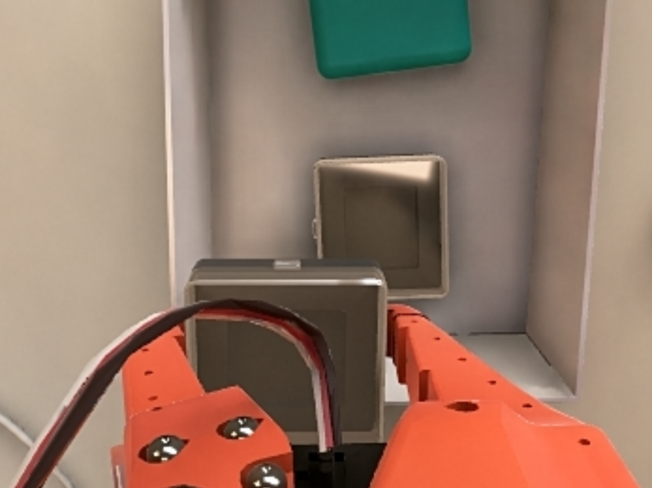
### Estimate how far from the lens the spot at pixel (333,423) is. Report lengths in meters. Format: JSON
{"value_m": 0.09}

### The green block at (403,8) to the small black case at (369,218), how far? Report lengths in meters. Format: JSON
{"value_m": 0.06}

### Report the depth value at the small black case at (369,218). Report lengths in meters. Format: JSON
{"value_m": 0.21}

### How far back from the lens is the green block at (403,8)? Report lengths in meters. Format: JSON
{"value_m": 0.19}

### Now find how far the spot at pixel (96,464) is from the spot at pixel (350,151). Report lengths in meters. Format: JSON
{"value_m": 0.15}

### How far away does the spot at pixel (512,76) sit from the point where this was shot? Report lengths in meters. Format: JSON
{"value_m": 0.21}

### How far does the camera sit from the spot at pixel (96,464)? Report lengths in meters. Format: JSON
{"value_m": 0.25}

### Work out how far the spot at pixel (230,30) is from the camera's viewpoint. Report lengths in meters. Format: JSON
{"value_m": 0.21}

